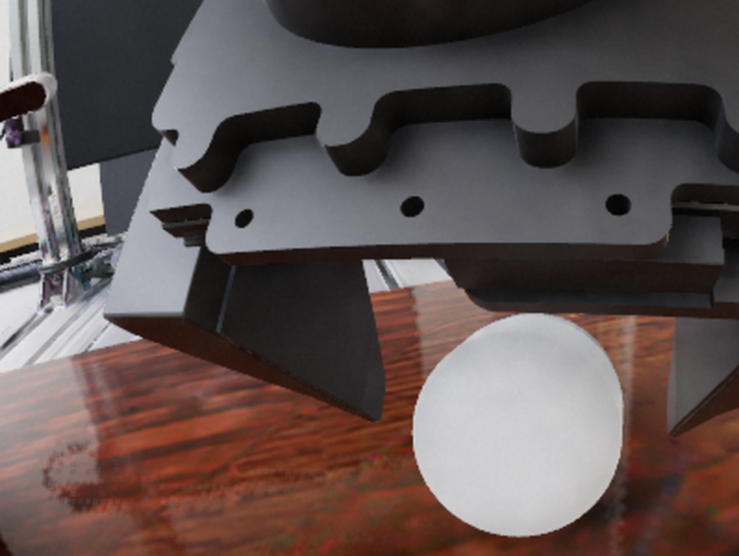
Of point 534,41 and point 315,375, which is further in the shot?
point 315,375

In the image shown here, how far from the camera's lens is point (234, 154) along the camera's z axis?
0.227 feet

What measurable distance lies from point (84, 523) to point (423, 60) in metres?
0.171

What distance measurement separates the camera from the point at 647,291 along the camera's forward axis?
0.058 metres

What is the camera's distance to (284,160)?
67 mm

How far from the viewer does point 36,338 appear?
37.4 centimetres

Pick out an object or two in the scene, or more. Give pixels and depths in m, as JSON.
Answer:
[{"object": "white light bulb", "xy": [532, 469], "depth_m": 0.100}, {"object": "black computer keyboard", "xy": [4, 278], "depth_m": 0.545}]

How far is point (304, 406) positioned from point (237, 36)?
0.163 m

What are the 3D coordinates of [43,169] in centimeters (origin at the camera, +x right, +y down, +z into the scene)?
(-28.2, -10.0, 44.1)

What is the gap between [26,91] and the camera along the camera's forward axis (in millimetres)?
374

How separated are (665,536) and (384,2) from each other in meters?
0.131

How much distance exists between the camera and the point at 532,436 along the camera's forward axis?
100 mm

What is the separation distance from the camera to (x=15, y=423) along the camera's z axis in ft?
0.783

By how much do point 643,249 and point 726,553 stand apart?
0.107m

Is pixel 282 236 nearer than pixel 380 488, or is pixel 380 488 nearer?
pixel 282 236

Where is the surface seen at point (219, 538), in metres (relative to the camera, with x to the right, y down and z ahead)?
(-0.044, 0.070, 0.146)

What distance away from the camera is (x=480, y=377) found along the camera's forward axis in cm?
10.6

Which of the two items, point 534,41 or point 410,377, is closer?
point 534,41
